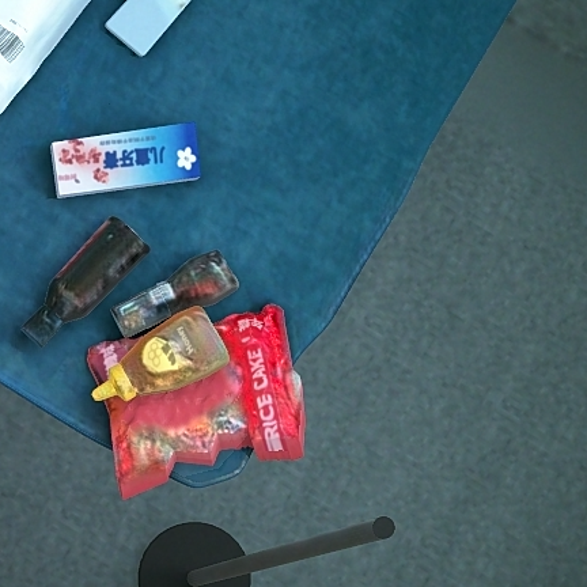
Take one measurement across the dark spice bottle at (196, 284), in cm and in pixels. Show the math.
Real span ~ 7.6 cm
Edges: (165, 300), (229, 268)
Apparent span = sqrt((229 - 165)**2 + (300 - 268)**2) = 72 px
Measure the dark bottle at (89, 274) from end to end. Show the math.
Real span ~ 11.9 cm
Edges: (54, 312), (132, 230)
Apparent span = sqrt((132 - 54)**2 + (312 - 230)**2) = 113 px
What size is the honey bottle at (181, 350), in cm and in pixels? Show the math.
Real span ~ 10.5 cm
Edges: (128, 379), (217, 331)
Apparent span = sqrt((217 - 128)**2 + (379 - 331)**2) = 101 px
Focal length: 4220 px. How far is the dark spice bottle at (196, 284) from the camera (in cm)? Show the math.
Depth = focal length * real span / apparent span = 4220 * 7.6 / 72 = 445.4 cm
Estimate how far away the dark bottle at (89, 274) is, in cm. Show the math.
Depth = focal length * real span / apparent span = 4220 * 11.9 / 113 = 444.4 cm
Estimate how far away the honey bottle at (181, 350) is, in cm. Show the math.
Depth = focal length * real span / apparent span = 4220 * 10.5 / 101 = 438.7 cm
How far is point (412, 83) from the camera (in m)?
4.520
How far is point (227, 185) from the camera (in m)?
4.499
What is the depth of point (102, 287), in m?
4.437
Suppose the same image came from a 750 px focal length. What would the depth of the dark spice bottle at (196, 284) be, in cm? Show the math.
Depth = focal length * real span / apparent span = 750 * 7.6 / 72 = 79.2 cm
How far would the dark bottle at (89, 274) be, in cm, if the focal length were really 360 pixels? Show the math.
Depth = focal length * real span / apparent span = 360 * 11.9 / 113 = 37.9 cm
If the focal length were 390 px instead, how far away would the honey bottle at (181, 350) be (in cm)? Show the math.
Depth = focal length * real span / apparent span = 390 * 10.5 / 101 = 40.5 cm
